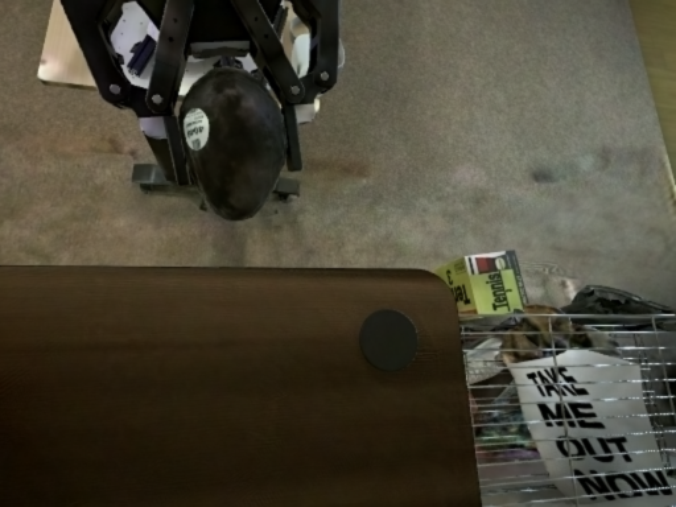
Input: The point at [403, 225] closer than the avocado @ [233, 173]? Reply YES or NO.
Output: NO
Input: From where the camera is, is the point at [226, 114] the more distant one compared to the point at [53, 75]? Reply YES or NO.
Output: NO
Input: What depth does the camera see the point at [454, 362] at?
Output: About 7.2 inches
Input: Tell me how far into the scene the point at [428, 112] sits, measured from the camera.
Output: About 76.7 inches
